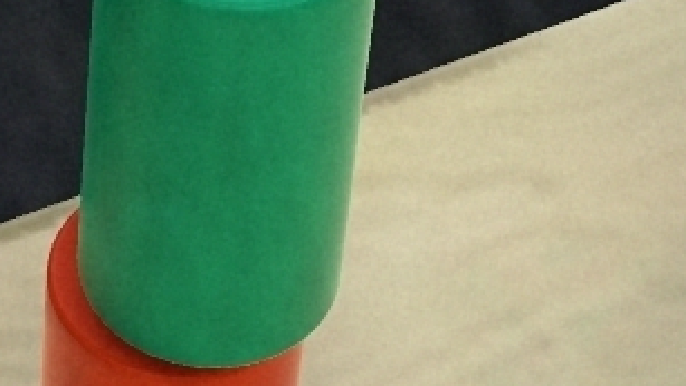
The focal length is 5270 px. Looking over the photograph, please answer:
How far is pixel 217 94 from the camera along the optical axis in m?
0.540

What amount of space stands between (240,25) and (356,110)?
29 mm

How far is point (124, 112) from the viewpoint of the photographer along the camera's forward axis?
550 millimetres

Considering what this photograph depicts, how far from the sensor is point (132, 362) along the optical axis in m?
0.577

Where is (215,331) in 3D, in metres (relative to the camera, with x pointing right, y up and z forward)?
(-0.014, -0.015, 0.571)

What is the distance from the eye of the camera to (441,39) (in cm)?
185.1

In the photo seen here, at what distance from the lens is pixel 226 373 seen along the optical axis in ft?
1.894

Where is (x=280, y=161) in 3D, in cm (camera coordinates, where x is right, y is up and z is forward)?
(-0.7, 0.3, 55.0)

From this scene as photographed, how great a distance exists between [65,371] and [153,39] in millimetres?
61

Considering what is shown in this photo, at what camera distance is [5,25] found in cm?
183.9

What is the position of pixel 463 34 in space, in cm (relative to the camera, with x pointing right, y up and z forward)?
(4.2, 5.6, 185.3)

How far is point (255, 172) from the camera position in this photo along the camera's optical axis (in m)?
0.551

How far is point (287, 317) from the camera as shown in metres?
0.573

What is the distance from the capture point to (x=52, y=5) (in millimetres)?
1847

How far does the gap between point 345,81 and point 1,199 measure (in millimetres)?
1247
